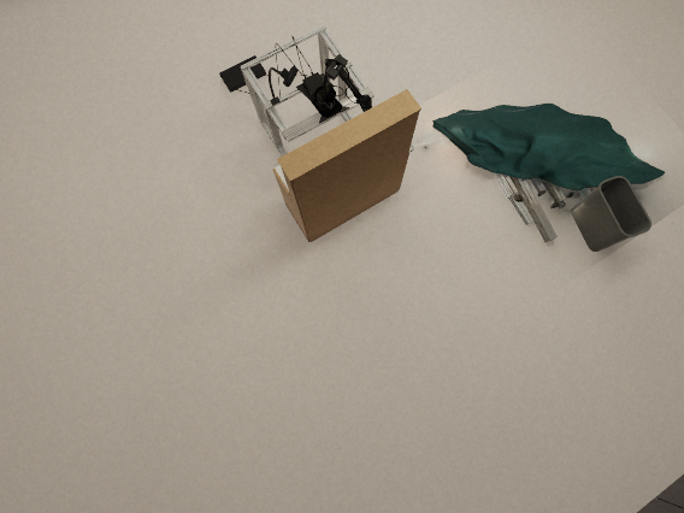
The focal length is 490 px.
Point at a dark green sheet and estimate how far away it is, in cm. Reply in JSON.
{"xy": [579, 159], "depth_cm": 290.0}
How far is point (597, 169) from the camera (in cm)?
289.6
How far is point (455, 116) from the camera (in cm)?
295.8
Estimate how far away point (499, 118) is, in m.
2.955
